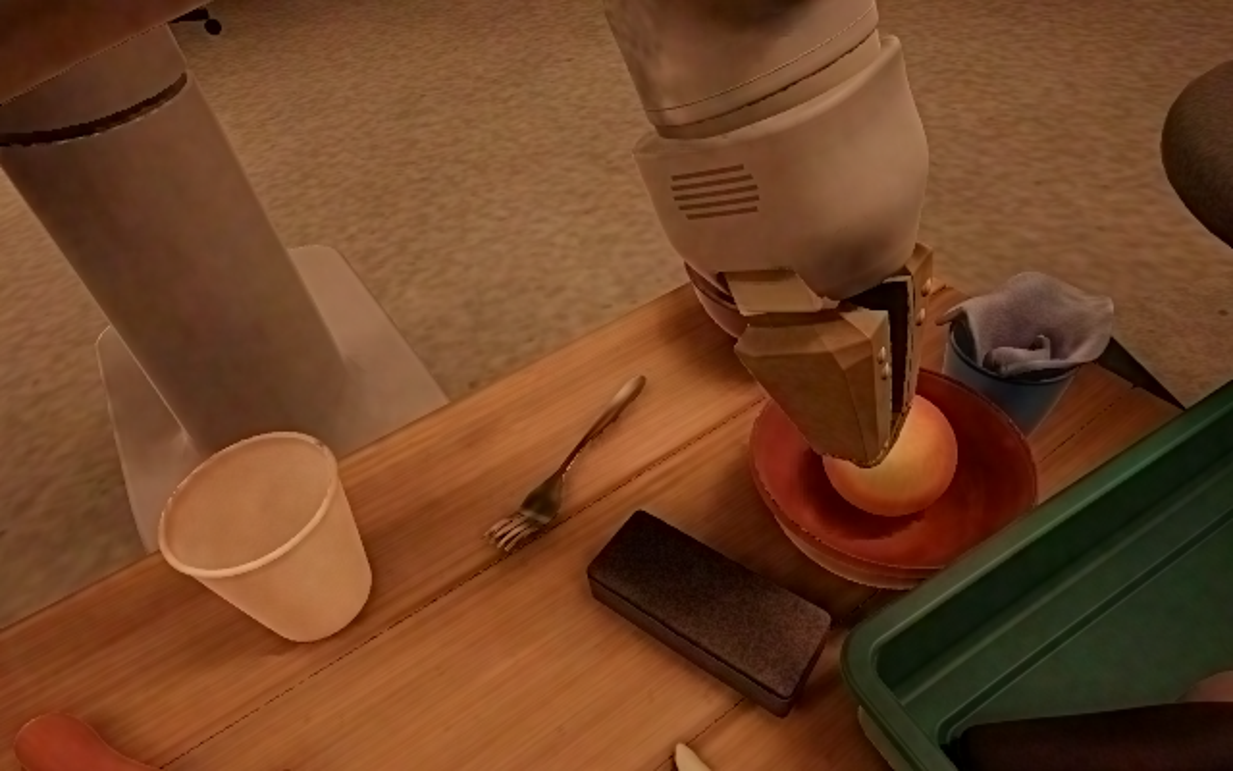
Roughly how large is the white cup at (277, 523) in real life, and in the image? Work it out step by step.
Real span: about 11.5 cm
Edge pixels: (193, 470), (371, 583)
Apparent span = sqrt((371 - 193)^2 + (583 - 470)^2) = 211 px
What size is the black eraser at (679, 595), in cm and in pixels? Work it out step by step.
Real span: about 12.5 cm
Edge pixels: (599, 551), (812, 670)
Apparent span = sqrt((812 - 599)^2 + (670 - 551)^2) = 244 px
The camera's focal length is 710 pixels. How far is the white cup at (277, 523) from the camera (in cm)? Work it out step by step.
Depth = focal length * real span / apparent span = 710 * 11.5 / 211 = 38.7 cm
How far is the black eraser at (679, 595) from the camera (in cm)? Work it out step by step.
Depth = focal length * real span / apparent span = 710 * 12.5 / 244 = 36.4 cm
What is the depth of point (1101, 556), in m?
0.389
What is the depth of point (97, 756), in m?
0.346
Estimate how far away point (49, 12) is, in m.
0.165
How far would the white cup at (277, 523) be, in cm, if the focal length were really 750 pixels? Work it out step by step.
Depth = focal length * real span / apparent span = 750 * 11.5 / 211 = 40.9 cm
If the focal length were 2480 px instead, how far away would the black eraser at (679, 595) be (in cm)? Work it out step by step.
Depth = focal length * real span / apparent span = 2480 * 12.5 / 244 = 127.0 cm
